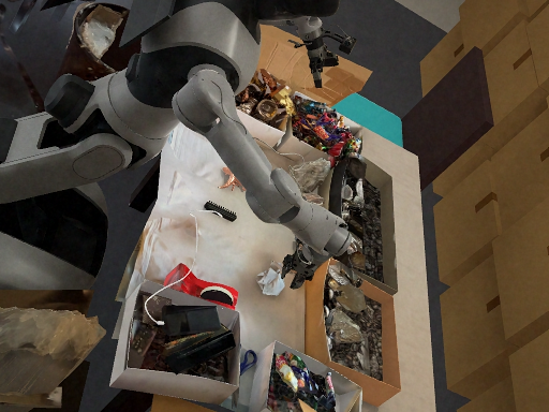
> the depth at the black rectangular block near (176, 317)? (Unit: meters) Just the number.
2.28
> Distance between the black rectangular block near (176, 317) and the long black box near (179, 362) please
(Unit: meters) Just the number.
0.13
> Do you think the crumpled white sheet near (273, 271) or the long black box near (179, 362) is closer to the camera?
long black box
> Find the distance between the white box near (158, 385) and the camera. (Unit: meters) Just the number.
2.21
